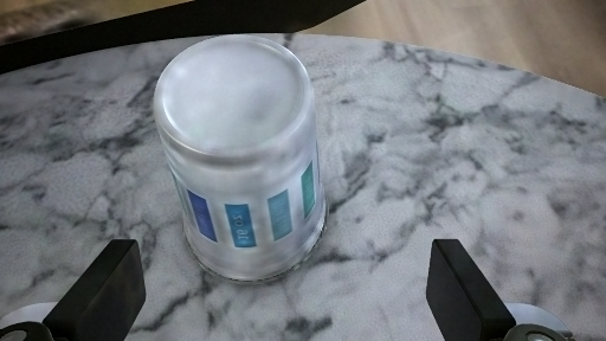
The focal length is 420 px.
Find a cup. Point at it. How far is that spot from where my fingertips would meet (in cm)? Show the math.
Where the fingertips would meet: at (288, 246), depth ~ 13.9 cm
Cup: at (247, 199), depth ~ 18.5 cm
Forward = object depth - fingertip depth = 18.5 - 13.9 = 4.6 cm
Right of the fingertips ~ -1.9 cm
Down from the fingertips ~ -1.2 cm
Distance = sqrt(forward**2 + right**2 + down**2) = sqrt(4.6**2 + (-1.9)**2 + (-1.2)**2) = 5.1 cm
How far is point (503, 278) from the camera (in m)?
0.26
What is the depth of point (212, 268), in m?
0.26
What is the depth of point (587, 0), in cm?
151.9
